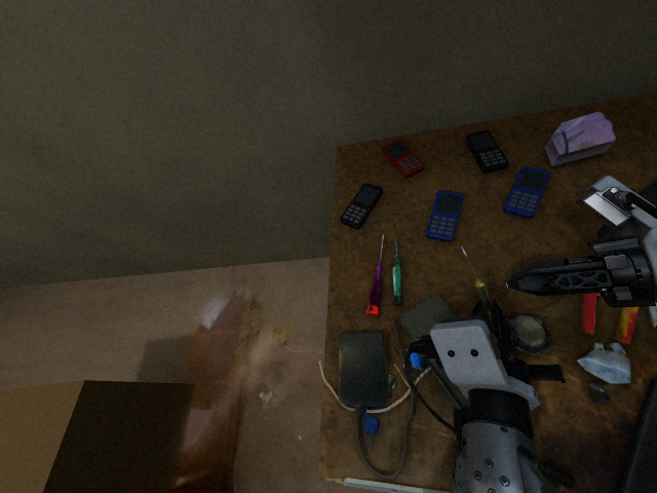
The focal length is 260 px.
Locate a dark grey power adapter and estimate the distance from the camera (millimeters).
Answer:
[356,351], 413 millimeters

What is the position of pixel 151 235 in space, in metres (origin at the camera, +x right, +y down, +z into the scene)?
(-0.793, -0.048, 1.172)

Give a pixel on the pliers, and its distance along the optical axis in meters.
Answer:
(624, 335), 0.354 meters

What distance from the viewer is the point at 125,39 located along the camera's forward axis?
510 mm

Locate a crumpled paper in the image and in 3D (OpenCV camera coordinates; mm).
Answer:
[607, 358], at (371, 150, 349)

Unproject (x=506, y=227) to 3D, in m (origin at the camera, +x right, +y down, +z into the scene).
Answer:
(0.325, -0.035, 0.478)

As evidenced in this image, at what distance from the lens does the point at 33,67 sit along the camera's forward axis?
557mm

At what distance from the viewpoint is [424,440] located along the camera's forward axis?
14.34 inches

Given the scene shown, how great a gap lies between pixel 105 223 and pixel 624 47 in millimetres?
1638

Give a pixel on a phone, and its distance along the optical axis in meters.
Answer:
[489, 152], 0.547 meters

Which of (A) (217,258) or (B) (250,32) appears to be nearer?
(B) (250,32)

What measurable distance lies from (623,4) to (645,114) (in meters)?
0.206

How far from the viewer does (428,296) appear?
45.4 centimetres

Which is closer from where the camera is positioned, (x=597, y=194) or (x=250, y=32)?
(x=597, y=194)

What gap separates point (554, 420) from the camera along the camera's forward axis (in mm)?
342

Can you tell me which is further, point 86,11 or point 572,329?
point 86,11

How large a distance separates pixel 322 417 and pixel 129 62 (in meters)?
0.778

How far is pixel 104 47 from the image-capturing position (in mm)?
523

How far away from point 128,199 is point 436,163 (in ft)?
3.384

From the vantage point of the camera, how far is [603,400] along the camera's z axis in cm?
32.8

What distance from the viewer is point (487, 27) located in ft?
1.588
